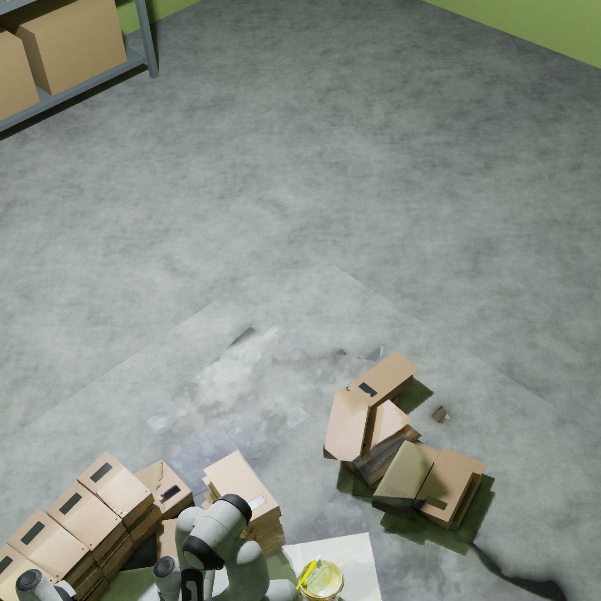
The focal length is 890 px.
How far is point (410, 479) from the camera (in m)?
3.077
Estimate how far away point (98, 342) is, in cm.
380.3
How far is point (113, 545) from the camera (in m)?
2.896
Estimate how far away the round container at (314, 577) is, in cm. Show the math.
True size ≈ 14.4 cm
Edges: (302, 568), (338, 596)
Size in the image = √((338 − 302)² + (596 − 568)²) = 46 px
Distance = focal length × true size / size in the image = 890 × 14.4 / 46 = 278.6 cm
